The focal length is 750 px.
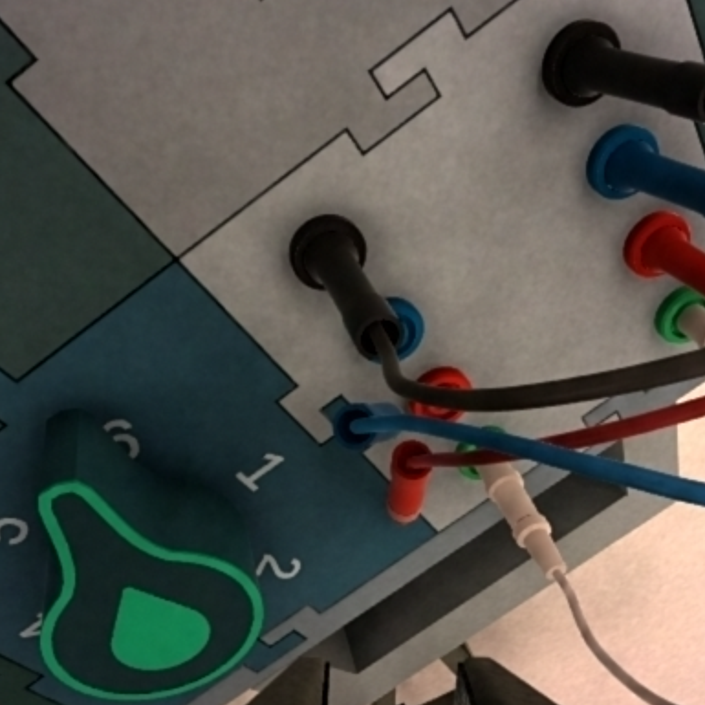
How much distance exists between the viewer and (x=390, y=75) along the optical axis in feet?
0.414

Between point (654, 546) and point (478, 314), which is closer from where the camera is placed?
point (478, 314)

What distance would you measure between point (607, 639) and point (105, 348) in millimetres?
348

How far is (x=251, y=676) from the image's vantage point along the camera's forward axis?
0.200 metres

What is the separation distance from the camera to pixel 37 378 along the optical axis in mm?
138

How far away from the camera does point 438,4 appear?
0.401 ft

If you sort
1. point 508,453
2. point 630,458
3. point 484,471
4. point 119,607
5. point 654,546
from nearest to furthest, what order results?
point 508,453, point 119,607, point 484,471, point 630,458, point 654,546

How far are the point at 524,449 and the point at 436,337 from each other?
0.239 ft

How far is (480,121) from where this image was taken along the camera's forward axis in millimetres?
135

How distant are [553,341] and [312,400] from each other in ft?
0.183

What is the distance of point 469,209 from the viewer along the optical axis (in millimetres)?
143

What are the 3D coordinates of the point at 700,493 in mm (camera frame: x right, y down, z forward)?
(35, 14, 74)

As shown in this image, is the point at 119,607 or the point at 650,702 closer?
the point at 650,702

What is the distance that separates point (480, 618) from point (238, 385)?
0.367ft

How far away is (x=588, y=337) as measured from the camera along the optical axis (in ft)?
0.554

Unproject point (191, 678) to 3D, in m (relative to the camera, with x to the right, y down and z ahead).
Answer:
(-0.035, 0.070, 0.160)

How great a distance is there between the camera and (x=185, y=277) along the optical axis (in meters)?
0.135
